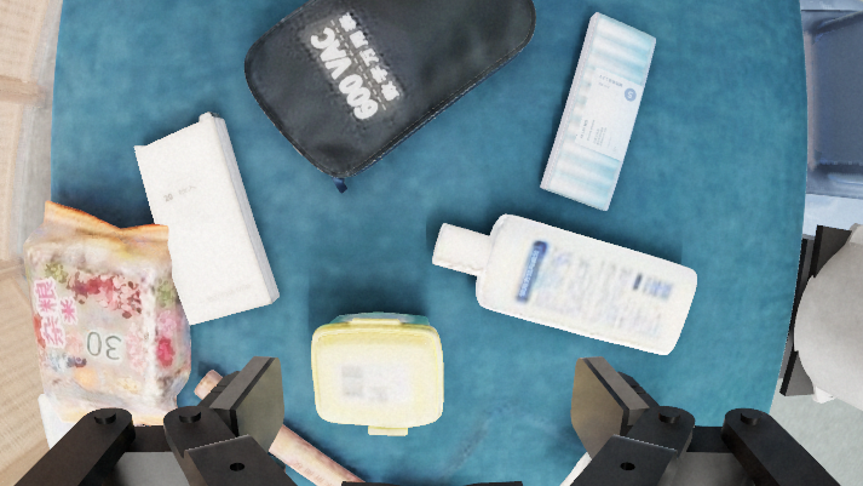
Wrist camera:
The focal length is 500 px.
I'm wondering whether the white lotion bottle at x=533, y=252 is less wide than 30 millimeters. no
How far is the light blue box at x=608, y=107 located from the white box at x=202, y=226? Roughly 321 millimeters in a straight line.
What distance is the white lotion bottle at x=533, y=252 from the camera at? It's roughly 347 millimeters from the lens.
